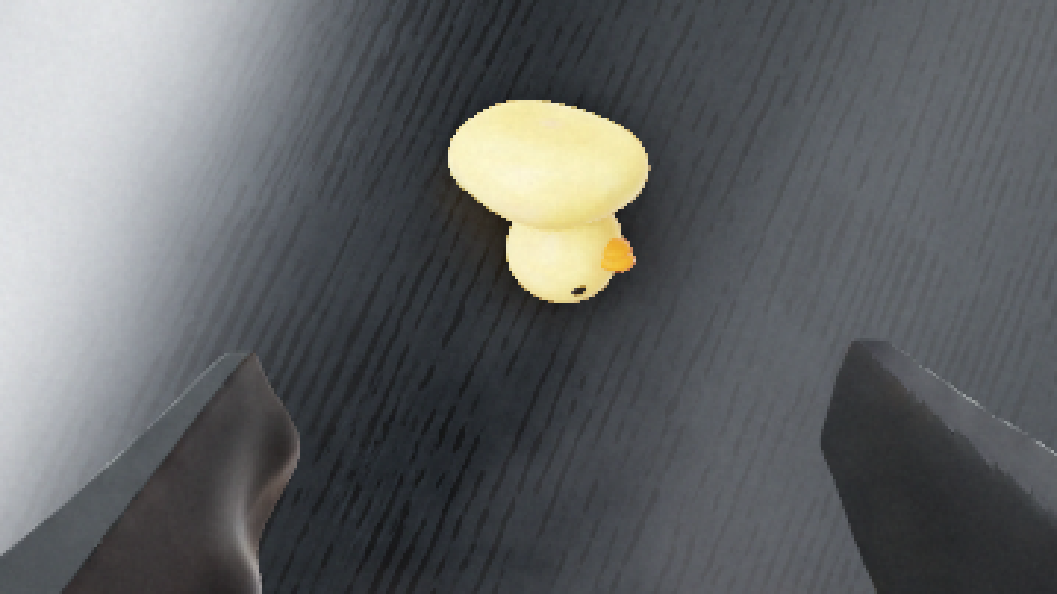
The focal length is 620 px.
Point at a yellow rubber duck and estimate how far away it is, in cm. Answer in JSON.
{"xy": [513, 151], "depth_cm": 13.2}
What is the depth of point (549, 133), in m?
0.140
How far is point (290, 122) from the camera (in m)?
0.164
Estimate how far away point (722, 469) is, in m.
0.172
